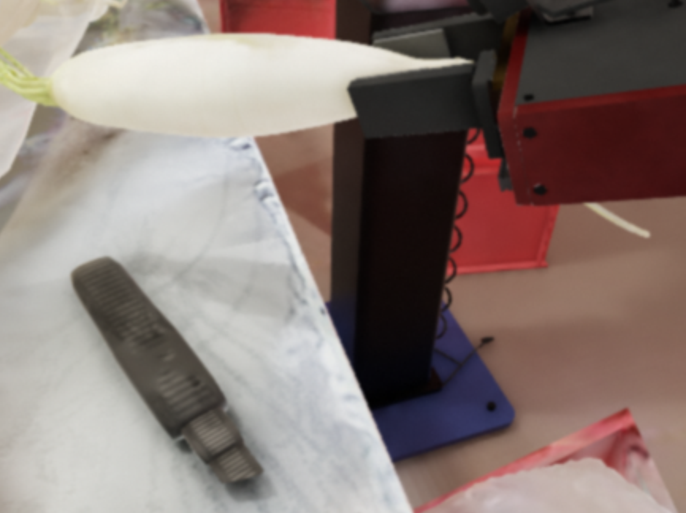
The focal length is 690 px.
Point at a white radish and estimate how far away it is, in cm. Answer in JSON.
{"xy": [249, 72], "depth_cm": 32.2}
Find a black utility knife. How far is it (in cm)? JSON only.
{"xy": [125, 311], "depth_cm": 37.0}
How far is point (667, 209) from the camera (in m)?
1.933
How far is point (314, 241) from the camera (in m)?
1.735
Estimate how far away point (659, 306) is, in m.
1.615
